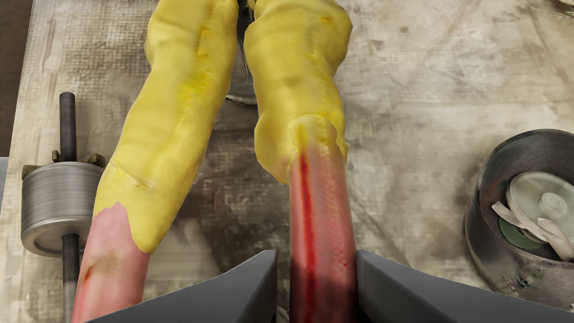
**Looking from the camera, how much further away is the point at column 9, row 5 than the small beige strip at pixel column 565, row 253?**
About 866mm

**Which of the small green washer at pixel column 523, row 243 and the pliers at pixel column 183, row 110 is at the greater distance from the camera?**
The small green washer

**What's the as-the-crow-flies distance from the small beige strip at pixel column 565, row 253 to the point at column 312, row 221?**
About 198mm

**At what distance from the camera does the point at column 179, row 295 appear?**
About 68mm

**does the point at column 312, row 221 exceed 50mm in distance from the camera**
Yep

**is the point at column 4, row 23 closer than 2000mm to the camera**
Yep

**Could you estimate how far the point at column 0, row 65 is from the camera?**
About 1048mm

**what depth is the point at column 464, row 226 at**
About 281mm

